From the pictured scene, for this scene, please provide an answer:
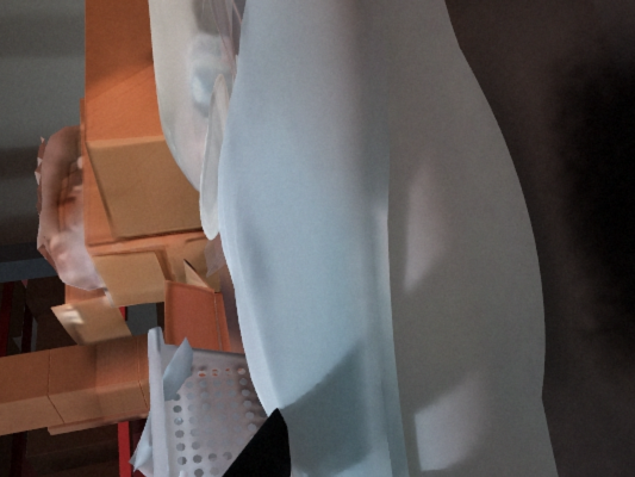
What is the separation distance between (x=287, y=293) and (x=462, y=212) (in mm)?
32

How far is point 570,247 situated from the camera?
104mm

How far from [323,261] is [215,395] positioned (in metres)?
0.451

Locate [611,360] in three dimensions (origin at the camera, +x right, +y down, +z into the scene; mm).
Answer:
(52, 21, 97)

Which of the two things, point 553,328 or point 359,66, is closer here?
point 359,66

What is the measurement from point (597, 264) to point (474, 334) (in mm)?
36

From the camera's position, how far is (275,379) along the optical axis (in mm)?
101

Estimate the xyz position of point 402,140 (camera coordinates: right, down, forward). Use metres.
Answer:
(0.013, -0.015, 0.084)

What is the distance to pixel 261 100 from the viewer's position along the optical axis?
0.106 m

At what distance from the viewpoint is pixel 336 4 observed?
3.23 inches

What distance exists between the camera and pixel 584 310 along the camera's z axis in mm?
102

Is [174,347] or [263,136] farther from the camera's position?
[174,347]

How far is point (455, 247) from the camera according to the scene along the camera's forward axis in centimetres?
7.9

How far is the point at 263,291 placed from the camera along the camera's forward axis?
101mm

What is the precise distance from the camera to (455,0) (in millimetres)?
133

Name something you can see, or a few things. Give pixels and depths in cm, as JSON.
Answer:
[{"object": "white plastic basket", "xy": [205, 360], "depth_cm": 52.6}]

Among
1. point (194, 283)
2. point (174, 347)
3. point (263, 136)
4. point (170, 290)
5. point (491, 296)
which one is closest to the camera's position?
point (491, 296)

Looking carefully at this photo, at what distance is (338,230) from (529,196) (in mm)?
52
